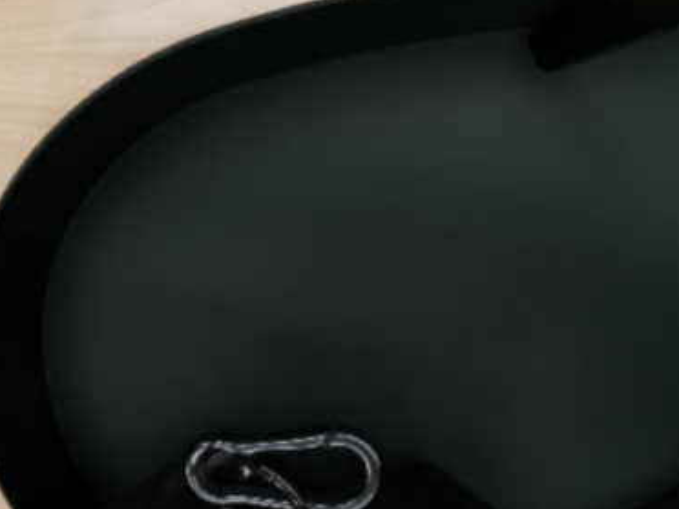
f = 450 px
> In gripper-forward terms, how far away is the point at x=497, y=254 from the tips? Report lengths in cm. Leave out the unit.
1
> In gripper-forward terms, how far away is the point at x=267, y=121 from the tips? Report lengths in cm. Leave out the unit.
2
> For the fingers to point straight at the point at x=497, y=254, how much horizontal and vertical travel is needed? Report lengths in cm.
right by 4 / up by 6
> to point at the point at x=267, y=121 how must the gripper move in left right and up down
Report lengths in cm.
left by 1 / up by 8
